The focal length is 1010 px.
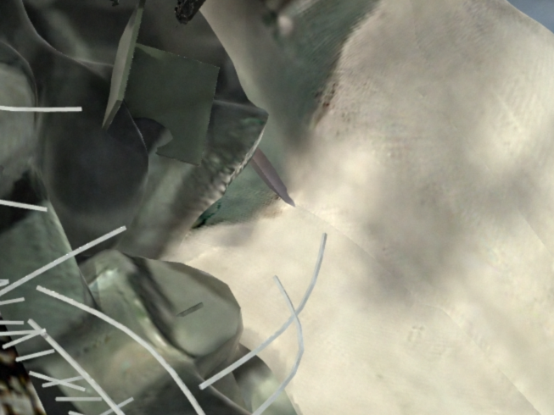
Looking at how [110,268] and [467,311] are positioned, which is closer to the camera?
[110,268]

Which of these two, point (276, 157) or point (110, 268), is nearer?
point (110, 268)

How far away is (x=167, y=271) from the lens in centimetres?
36.2

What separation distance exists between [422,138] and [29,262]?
166 mm

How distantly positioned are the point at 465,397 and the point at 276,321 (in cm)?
7.8

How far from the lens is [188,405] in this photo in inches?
12.20

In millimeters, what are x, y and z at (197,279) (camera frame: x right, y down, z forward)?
(-29, 26, 362)

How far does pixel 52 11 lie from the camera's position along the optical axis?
41.9 cm

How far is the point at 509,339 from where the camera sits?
0.39 m

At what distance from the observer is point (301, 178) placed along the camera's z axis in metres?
0.46

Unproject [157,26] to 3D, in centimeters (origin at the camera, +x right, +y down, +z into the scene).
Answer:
(-5.2, -7.9, 43.6)

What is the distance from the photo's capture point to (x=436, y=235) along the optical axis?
0.41 meters

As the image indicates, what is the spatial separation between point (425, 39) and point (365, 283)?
0.10 meters

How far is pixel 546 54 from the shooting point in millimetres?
396

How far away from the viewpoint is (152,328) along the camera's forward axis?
0.34 meters

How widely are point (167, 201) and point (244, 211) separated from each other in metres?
0.05

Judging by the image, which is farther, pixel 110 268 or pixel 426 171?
pixel 426 171

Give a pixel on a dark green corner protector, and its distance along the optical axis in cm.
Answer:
(155,76), 40.9 cm
